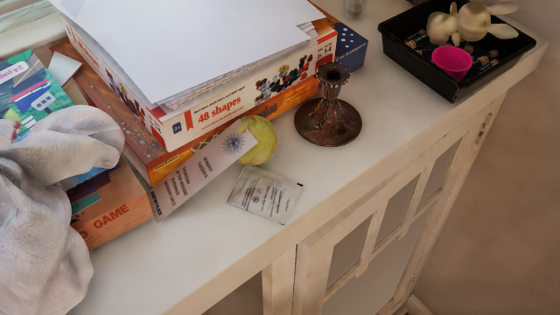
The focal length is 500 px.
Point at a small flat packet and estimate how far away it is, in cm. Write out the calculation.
Pixel: (271, 193)
Edges: (235, 182), (293, 205)
Apparent size = sqrt((293 - 235)^2 + (205 - 182)^2) = 62 px
Actual size ≈ 7.8 cm
Depth = focal length * actual size / apparent size = 500 * 7.8 / 62 = 62.9 cm
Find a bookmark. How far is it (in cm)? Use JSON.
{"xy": [168, 192], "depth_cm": 60.2}
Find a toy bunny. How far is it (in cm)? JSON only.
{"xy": [446, 24], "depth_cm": 76.5}
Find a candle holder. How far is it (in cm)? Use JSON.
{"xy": [341, 127], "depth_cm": 67.7}
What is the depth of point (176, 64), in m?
0.584
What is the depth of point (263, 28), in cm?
63.3
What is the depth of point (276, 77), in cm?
62.7
